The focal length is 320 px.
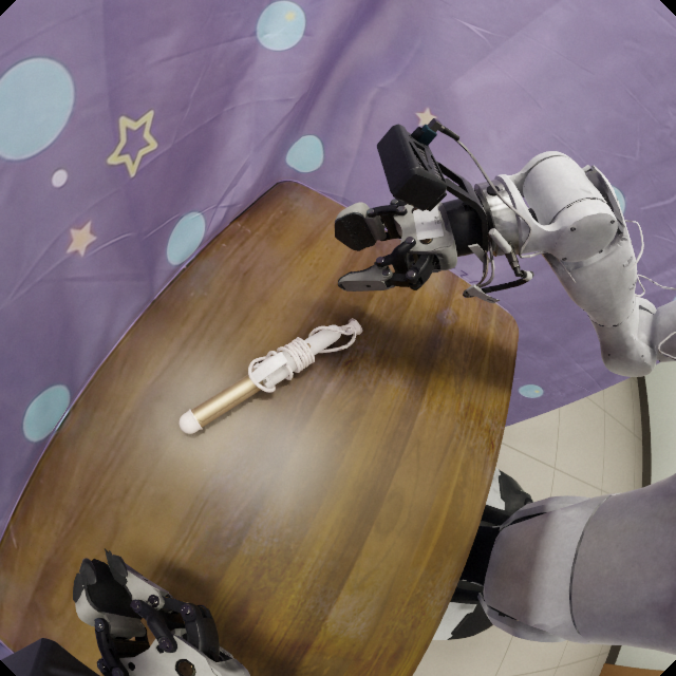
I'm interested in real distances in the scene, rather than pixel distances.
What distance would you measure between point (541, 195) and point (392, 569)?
0.475m

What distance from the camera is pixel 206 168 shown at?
0.368 metres

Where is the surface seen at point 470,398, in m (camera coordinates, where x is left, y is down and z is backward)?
(-0.224, 0.103, -0.507)

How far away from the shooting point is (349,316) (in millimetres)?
504

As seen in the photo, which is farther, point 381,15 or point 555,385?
point 555,385

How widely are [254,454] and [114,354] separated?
0.235 metres

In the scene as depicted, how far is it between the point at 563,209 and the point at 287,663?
59.0 cm

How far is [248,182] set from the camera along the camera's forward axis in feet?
1.552

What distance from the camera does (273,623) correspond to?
0.280m

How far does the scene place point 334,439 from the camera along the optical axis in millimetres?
412

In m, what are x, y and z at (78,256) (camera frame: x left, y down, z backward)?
(0.251, -0.079, -0.234)

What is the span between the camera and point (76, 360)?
298 mm

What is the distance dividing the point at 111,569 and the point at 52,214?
0.893 ft

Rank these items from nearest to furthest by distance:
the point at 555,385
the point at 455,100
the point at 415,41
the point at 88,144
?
the point at 88,144 < the point at 415,41 < the point at 455,100 < the point at 555,385

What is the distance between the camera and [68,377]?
29.2 cm

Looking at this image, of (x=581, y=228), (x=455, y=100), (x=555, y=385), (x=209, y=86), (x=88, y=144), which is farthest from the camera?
(x=555, y=385)

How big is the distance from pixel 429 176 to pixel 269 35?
319 millimetres

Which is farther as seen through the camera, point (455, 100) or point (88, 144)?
point (455, 100)

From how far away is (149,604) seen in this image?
12.1cm

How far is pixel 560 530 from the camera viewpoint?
11.51 inches

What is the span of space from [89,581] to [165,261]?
39.6 centimetres

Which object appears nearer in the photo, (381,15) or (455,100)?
(381,15)

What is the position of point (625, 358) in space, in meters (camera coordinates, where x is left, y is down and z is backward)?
(-0.433, 0.031, -0.347)
